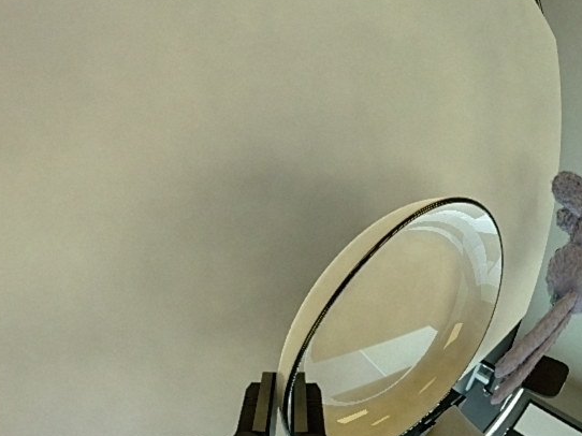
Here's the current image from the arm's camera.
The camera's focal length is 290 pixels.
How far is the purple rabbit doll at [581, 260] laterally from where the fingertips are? Approximately 36.7 centimetres right.
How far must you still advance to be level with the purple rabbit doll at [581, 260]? About 12.8 centimetres.
